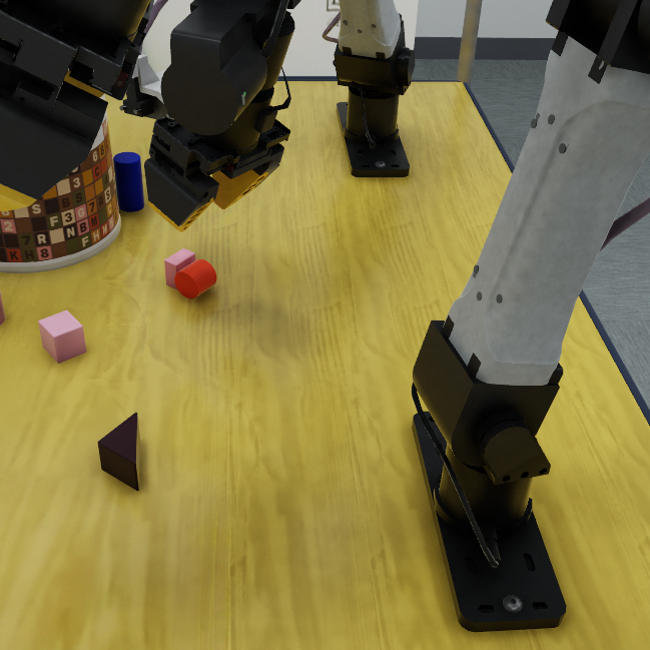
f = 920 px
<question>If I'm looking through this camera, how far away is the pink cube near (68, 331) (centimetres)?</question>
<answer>77.5</answer>
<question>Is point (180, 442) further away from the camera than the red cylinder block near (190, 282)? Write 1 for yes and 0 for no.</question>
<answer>0</answer>
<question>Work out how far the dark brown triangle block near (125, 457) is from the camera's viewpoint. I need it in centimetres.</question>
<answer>65.7</answer>
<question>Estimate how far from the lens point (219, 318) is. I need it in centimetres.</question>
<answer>84.6</answer>
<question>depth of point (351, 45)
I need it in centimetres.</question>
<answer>102.9</answer>
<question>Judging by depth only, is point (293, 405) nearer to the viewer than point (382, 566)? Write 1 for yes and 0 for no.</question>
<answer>0</answer>
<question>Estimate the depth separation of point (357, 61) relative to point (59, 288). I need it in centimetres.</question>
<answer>17.1</answer>
